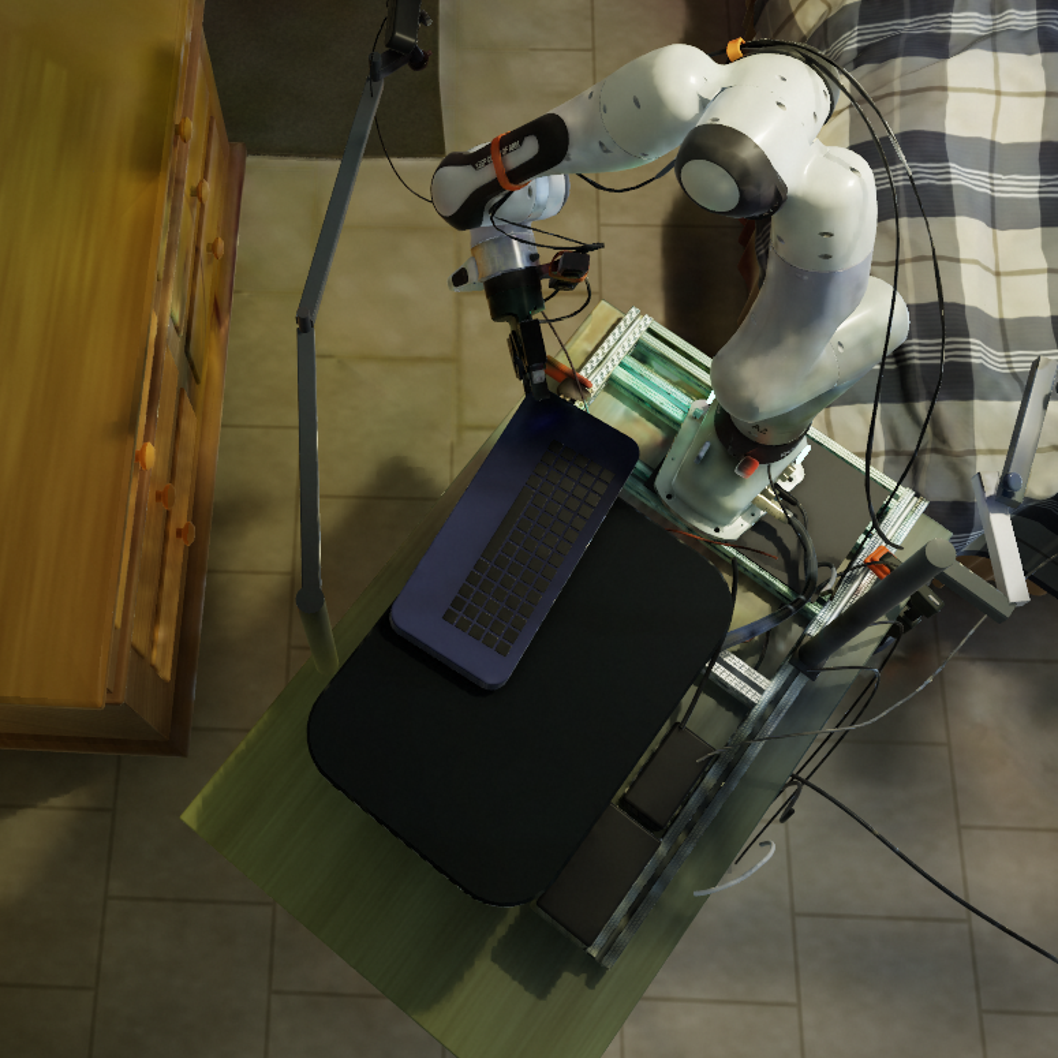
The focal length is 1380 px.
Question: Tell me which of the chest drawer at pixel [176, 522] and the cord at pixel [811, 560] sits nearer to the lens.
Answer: The cord

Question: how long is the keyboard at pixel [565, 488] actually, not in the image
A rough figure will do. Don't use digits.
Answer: Thirty-eight centimetres

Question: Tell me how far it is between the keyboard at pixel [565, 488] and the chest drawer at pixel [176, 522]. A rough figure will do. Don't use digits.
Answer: Ninety-one centimetres

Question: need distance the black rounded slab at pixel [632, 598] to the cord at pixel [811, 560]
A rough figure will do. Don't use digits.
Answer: Twenty-nine centimetres

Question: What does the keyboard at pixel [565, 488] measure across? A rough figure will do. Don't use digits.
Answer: Seventeen centimetres

